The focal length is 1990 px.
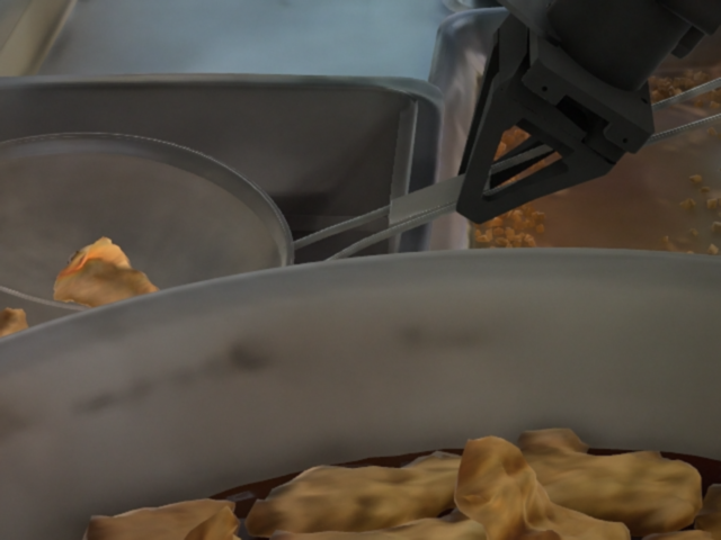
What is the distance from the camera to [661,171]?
4.218ft

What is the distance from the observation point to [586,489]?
58.9 cm

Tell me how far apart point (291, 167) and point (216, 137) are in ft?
0.17

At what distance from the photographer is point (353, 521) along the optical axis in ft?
1.95

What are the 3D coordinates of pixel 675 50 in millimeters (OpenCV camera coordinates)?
(145, -101, 915)

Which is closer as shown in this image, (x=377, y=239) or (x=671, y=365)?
(x=671, y=365)

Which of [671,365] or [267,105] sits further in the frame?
[267,105]

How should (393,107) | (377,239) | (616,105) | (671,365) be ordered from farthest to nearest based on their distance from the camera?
(393,107) > (377,239) > (616,105) > (671,365)

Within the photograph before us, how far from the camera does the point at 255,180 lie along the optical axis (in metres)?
1.26

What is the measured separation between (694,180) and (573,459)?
0.69 metres

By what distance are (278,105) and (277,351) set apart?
0.62 m

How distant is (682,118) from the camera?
1.34 m

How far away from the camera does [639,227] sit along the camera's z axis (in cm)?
122.9

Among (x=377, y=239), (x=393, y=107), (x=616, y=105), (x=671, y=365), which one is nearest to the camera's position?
(x=671, y=365)

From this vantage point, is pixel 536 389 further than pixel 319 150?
No

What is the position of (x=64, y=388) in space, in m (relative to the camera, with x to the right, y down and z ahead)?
(-0.092, 0.037, 0.618)

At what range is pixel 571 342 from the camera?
0.62 metres

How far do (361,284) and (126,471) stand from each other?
0.310 ft

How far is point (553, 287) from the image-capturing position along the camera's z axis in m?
0.63

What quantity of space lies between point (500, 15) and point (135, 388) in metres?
0.84

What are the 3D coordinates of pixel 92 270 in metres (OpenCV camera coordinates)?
(-0.141, 0.000, 1.046)

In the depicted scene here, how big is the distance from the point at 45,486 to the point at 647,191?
28.37 inches

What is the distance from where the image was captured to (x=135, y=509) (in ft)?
2.03
